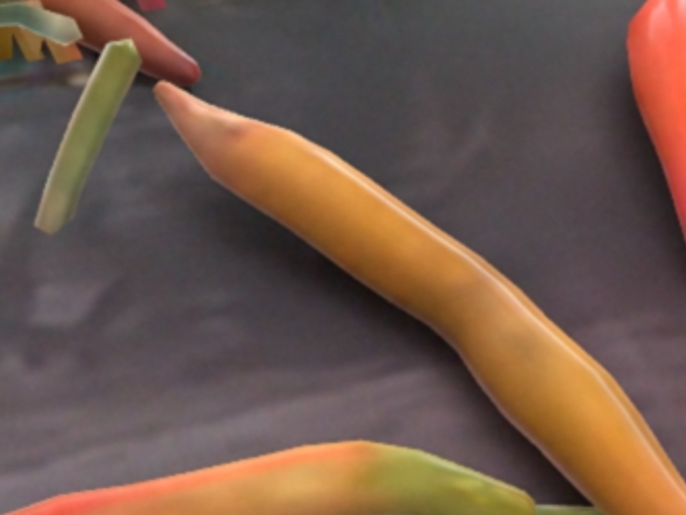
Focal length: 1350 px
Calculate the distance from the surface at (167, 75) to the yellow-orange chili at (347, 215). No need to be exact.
5 centimeters
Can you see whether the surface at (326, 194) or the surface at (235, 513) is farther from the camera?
the surface at (326, 194)
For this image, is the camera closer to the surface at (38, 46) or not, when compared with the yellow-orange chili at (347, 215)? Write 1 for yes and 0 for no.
0
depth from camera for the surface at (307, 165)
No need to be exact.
15 centimeters
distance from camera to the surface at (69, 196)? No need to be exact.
16 centimeters
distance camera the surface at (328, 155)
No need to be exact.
16 centimeters
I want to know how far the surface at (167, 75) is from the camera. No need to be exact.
18 centimeters
